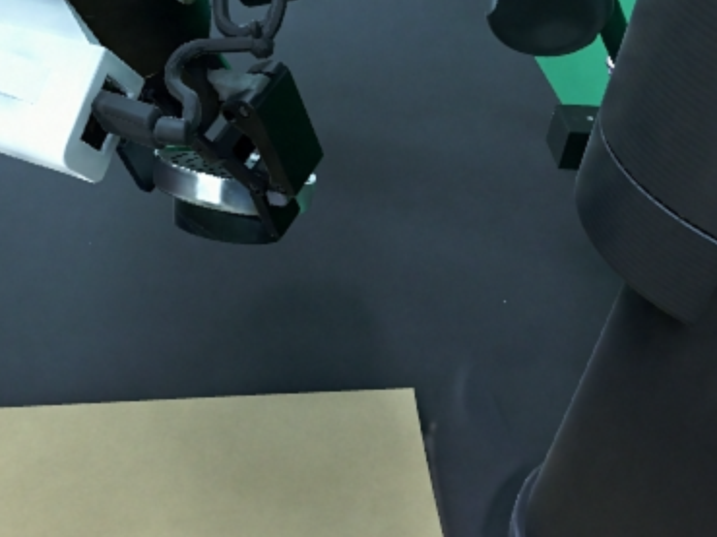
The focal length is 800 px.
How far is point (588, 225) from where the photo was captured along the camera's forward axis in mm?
276

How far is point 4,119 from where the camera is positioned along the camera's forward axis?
0.252 m

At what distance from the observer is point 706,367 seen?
0.788ft

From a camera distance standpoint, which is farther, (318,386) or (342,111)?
(342,111)

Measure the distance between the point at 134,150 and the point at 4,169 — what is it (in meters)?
0.218

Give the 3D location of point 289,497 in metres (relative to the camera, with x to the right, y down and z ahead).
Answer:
(-0.036, 0.118, 0.410)

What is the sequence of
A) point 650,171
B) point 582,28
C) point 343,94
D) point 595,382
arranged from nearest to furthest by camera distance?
point 650,171 → point 595,382 → point 582,28 → point 343,94

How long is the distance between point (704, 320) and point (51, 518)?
0.314 m

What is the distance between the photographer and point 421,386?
481 mm

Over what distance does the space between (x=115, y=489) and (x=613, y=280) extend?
1.199ft

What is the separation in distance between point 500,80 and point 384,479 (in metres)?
0.481

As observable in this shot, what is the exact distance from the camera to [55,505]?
15.55 inches

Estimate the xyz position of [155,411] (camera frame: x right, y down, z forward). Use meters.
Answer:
(-0.109, 0.078, 0.432)

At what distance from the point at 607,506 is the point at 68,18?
0.259 metres

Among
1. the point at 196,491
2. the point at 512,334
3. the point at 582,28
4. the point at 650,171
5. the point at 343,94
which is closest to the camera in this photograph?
the point at 650,171

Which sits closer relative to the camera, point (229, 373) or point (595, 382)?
point (595, 382)

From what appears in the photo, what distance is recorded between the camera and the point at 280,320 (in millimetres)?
512

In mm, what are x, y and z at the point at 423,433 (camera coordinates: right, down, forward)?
(37, 95, 455)

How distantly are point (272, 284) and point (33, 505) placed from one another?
0.673 ft

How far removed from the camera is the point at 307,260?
1.830 ft

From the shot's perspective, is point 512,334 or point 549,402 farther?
point 512,334

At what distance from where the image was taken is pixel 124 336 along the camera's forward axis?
1.607 feet

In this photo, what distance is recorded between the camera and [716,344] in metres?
0.235
